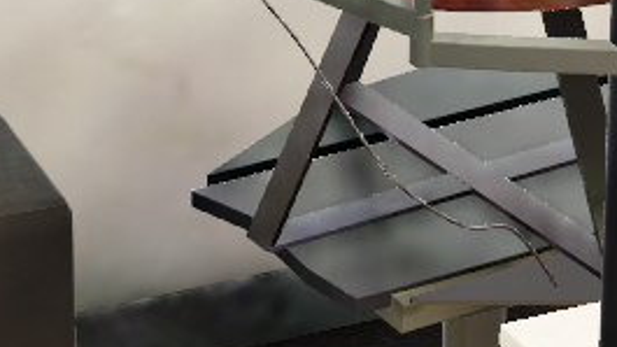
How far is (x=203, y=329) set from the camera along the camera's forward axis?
5.318 metres

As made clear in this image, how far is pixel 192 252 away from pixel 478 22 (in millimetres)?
533

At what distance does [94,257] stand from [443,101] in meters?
0.766

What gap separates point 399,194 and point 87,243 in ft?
2.953

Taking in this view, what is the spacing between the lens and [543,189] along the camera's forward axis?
14.486ft

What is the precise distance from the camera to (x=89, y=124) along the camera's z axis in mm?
5096

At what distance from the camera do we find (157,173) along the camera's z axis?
517.8cm

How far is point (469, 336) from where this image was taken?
4.486 meters

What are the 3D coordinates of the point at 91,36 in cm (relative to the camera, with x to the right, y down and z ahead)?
(-29.9, -18.9, 503.7)

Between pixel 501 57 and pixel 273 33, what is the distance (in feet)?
6.428

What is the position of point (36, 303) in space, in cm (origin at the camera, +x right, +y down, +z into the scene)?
(-33.7, 16.1, 451.8)

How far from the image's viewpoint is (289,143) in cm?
428.0

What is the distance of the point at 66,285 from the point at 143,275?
2.362 ft

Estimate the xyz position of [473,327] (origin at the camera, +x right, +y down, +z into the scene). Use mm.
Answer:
(203, 188, 4479)

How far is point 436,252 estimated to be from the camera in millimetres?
4273

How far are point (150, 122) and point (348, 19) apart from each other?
939mm

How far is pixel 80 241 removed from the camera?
517.3 cm

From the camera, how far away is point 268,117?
205.33 inches
